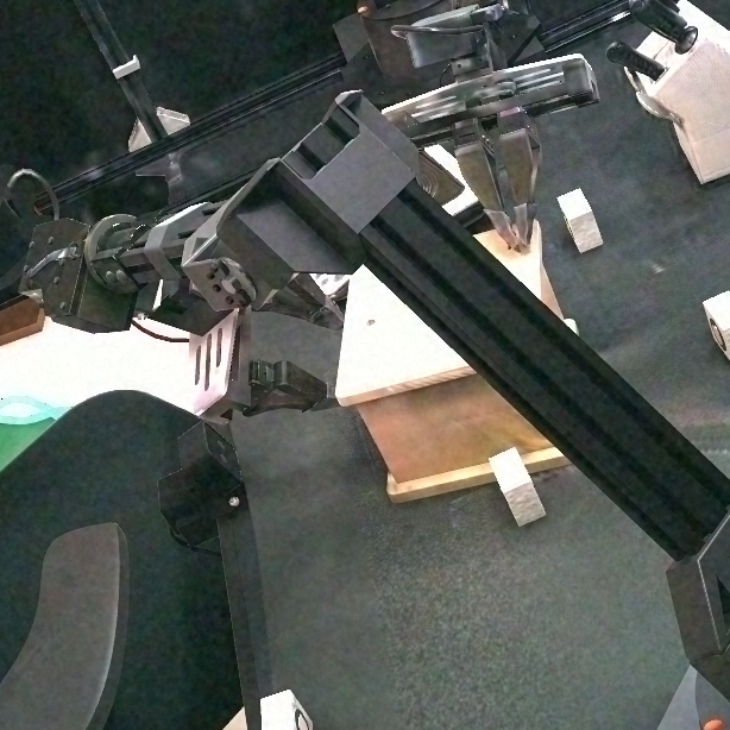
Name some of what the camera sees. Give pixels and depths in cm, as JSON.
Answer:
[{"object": "white box", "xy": [585, 238], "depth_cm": 117.3}]

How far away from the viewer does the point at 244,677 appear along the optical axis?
38.71 inches

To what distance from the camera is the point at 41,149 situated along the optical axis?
1.645 meters

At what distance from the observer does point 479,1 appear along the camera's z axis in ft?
3.298

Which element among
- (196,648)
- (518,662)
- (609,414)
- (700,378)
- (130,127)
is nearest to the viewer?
(609,414)

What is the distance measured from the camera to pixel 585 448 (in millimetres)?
631

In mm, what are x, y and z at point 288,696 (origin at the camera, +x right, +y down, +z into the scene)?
(-48, 208, 897)

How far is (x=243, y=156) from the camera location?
1.559m

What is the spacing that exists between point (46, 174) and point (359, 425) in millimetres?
698

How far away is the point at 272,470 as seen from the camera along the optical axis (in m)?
1.128

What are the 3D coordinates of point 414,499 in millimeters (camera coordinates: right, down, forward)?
(36, 98, 1038)

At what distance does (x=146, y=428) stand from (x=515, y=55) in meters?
0.585

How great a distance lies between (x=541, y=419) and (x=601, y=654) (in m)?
0.285

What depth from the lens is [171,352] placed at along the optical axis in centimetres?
273.5

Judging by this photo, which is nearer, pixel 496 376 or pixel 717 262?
pixel 496 376

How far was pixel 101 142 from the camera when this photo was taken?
1.630 m

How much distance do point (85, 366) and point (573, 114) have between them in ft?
5.468

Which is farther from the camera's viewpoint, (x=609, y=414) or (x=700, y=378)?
(x=700, y=378)
